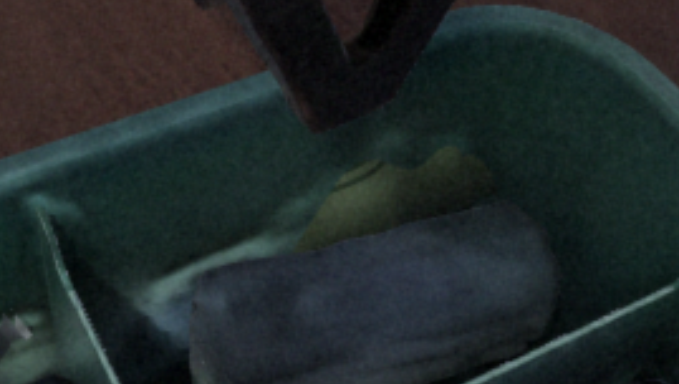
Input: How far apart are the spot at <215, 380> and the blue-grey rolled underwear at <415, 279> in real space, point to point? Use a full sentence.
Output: The Euclidean distance from the spot at <215, 380> to the blue-grey rolled underwear at <415, 279> measures 46 millimeters.
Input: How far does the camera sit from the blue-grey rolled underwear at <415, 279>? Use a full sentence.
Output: The blue-grey rolled underwear at <415, 279> has a depth from the camera of 210 millimeters.
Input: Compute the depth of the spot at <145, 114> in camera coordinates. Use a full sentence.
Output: The spot at <145, 114> has a depth from the camera of 176 millimeters.
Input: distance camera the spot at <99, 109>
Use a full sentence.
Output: The spot at <99, 109> lies at roughly 287 millimeters from the camera.
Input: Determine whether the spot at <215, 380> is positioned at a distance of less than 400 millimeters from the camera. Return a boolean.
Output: True
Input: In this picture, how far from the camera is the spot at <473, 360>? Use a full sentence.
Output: Seen from the camera, the spot at <473, 360> lies at a depth of 229 millimeters.
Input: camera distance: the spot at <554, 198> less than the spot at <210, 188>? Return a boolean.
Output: False
